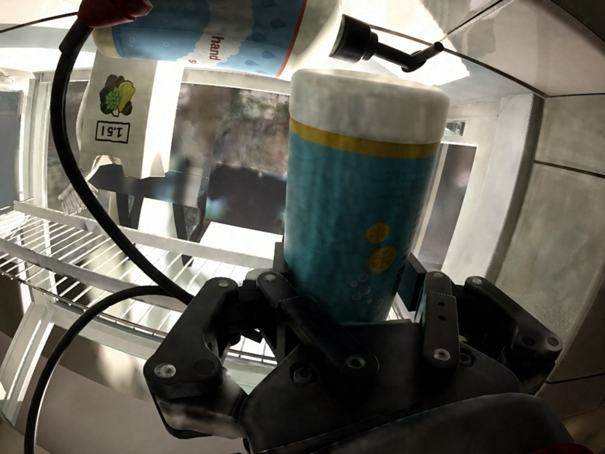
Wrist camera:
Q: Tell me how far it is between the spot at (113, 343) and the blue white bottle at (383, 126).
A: roughly 846mm
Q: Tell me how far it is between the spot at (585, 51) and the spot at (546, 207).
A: roughly 136mm
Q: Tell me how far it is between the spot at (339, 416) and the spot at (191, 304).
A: roughly 61mm
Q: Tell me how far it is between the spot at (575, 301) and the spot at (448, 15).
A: roughly 208mm
